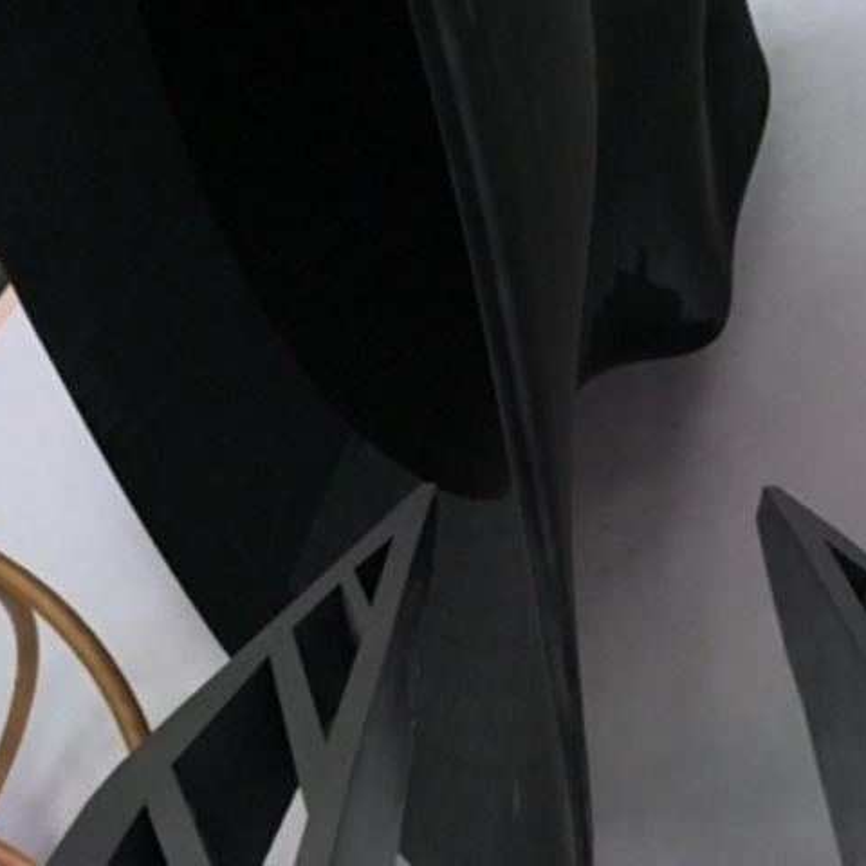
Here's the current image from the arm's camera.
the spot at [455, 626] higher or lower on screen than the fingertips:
Lower
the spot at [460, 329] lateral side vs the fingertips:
Left
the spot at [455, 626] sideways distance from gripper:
Left 0.022m
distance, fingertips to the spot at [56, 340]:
0.247m
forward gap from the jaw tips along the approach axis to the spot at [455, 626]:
0.051m
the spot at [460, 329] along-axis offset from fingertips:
0.134m
